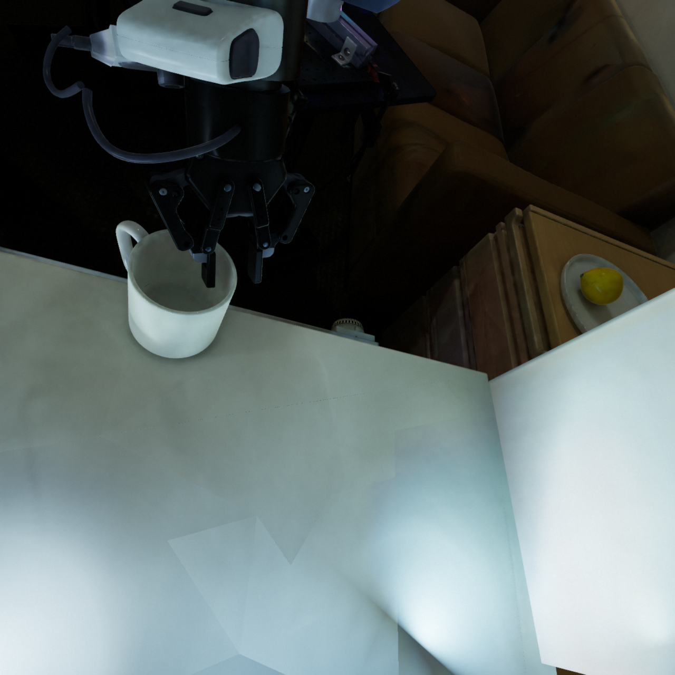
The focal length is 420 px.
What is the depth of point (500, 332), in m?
0.911
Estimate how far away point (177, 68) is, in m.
0.230
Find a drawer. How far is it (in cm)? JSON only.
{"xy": [448, 324], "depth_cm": 110.6}
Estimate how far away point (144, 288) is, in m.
0.440
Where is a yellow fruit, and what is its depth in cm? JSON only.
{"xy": [608, 283], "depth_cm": 81.4}
